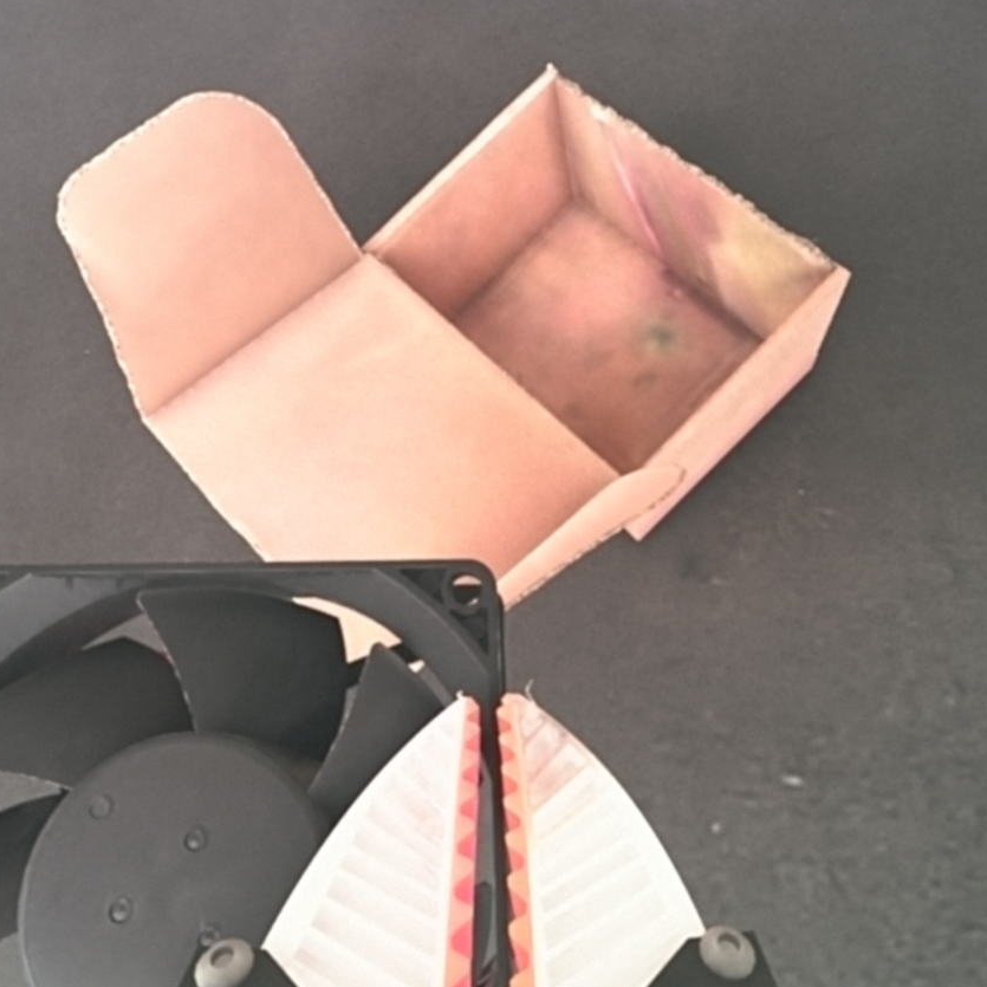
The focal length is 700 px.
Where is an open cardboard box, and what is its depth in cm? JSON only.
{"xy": [554, 371], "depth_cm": 38.2}
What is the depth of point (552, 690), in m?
0.34
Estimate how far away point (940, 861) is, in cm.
29.6
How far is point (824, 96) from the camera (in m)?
0.39
